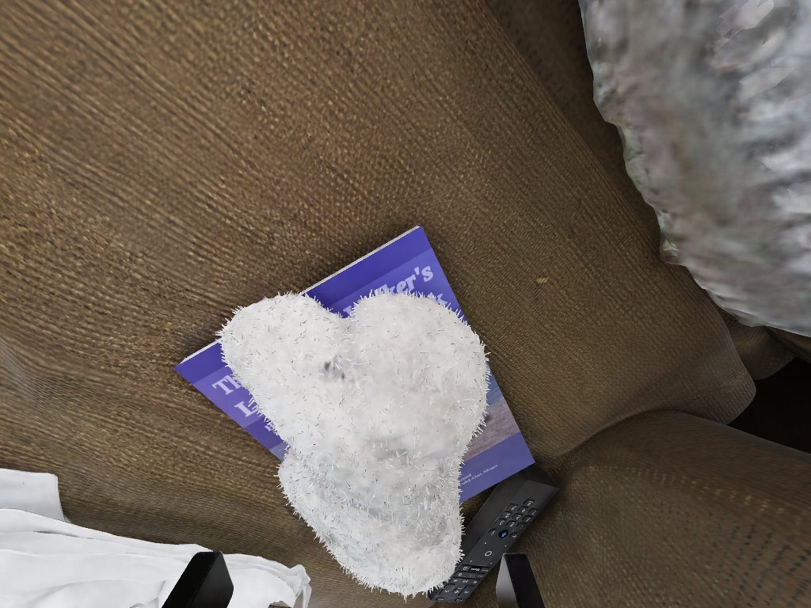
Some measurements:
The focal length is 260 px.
13in forward along the gripper axis — would that still leave it short of pixel (704, 384)? (Y/N)
Answer: N
gripper to pixel (471, 507): go left or go right? Reply in plain English.
Answer: Relative to my fingers, pixel (471, 507) is on my right.
If we only count the gripper's forward direction, how far is pixel (471, 507) from the fingertips? A rough figure will do. Reply in plain English.
Answer: The gripper's remaining advance to be level with pixel (471, 507) is 5in.
Compared with the jaws, is pixel (459, 430) on the left or the right? Reply in plain English.
Answer: To line up with pixel (459, 430), the gripper must shift right.
What is the lateral distance, with direction, from the gripper tips to pixel (704, 384)? A rough figure will do. Reply in plain English.
Answer: Lining my fingers up with pixel (704, 384) takes a sideways move of 12in right.
Sighting down the gripper, is the white plush toy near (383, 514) within 0.98in of that line? (Y/N)
Answer: Y
Give me the range from the camera to the white plush toy. A rough figure will do. Reply in plain English.
Answer: From the lens, the white plush toy is about 4in away.
